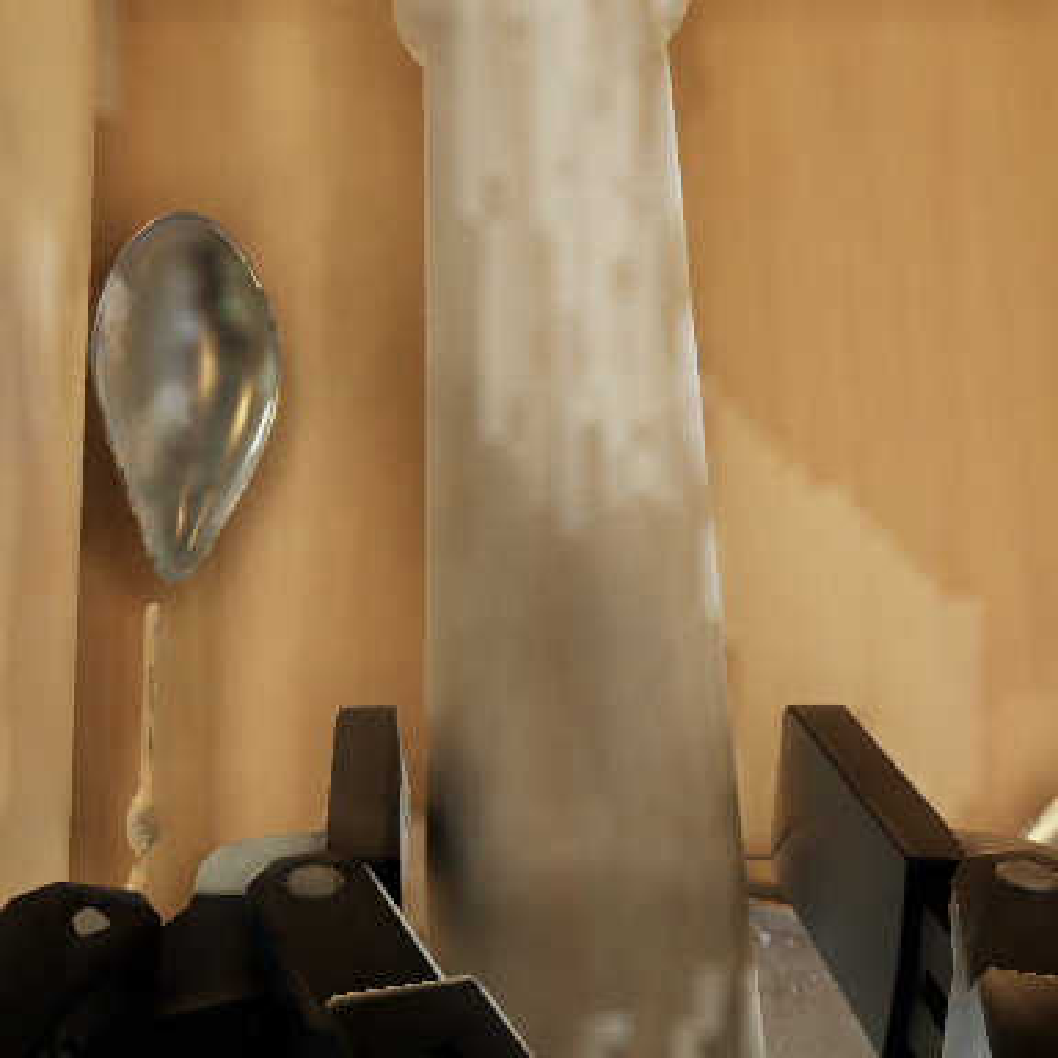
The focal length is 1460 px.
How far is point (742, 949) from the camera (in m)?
0.155
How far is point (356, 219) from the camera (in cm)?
22.1
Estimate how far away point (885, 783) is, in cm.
14.7
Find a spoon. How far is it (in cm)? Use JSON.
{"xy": [208, 329], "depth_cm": 20.7}
